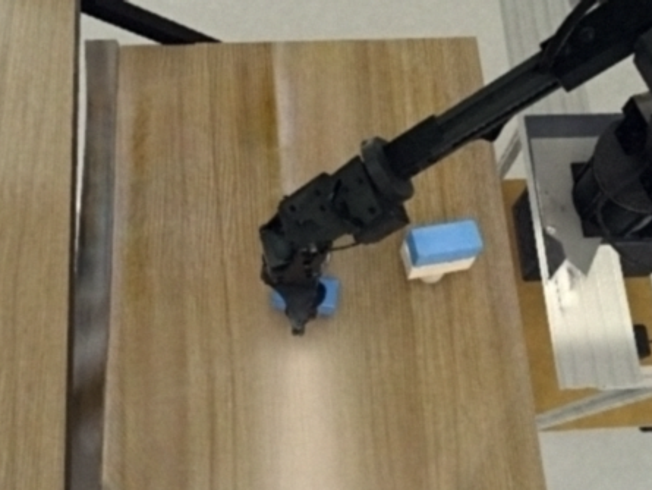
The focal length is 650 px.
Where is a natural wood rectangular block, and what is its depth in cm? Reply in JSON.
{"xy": [416, 273], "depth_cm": 61.2}
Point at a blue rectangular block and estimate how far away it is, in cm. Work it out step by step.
Pixel: (459, 244)
Edge pixels: (407, 248), (480, 236)
Size in the image = √((480 - 407)² + (248 - 236)²) = 74 px
True size ≈ 6.5 cm
Distance = focal length × true size / size in the image = 650 × 6.5 / 74 = 57.1 cm
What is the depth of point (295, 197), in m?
0.463
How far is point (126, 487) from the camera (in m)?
0.584
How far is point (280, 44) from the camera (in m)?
0.733
